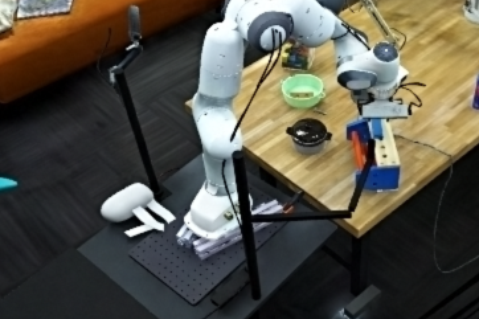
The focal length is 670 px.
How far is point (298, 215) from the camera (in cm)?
167.8
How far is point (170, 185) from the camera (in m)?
2.283
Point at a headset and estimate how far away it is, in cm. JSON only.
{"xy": [126, 203], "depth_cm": 214.6}
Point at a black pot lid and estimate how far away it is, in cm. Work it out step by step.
Position in the image: (312, 131)
Endpoints: (291, 130), (326, 130)
Size in the image = 326 - 291 = 35 px
Real size ≈ 12.2 cm
Depth = focal length × real size / size in the image = 670 × 12.2 / 35 = 233.5 cm
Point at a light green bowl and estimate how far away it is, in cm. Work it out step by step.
Position in the image: (307, 86)
Endpoints: (284, 95), (322, 85)
Size in the image = √((322 - 284)² + (95 - 85)²) = 39 px
Real size ≈ 14.8 cm
Depth = focal length × real size / size in the image = 670 × 14.8 / 39 = 254.3 cm
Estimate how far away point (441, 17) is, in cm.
285.8
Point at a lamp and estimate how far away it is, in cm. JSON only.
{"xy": [332, 0], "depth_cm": 222.4}
